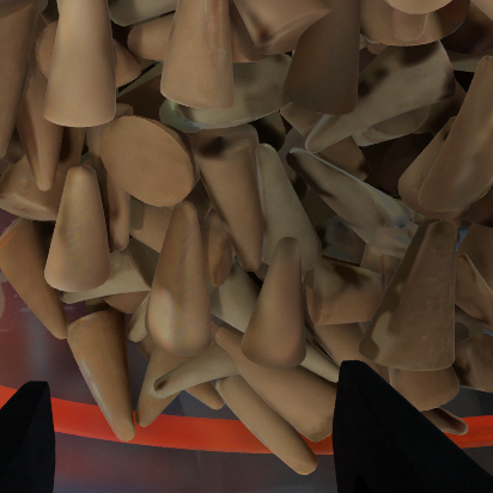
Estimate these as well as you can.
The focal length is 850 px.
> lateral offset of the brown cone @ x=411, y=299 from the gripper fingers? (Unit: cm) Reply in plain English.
For the fingers to line up with the brown cone @ x=411, y=299, the hand should shift 5.4 cm to the right.
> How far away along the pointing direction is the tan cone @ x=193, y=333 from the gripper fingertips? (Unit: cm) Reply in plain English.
The approach-axis offset between the TCP and the tan cone @ x=193, y=333 is 9.4 cm.
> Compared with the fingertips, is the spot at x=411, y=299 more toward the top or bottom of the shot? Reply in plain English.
The spot at x=411, y=299 is nearer the top of the shot than the fingertips.
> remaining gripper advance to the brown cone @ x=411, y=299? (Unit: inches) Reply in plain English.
Along the gripper's pointing direction, the brown cone @ x=411, y=299 lies ahead of the fingertips by 3.2 in.
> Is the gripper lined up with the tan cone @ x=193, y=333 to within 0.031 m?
no
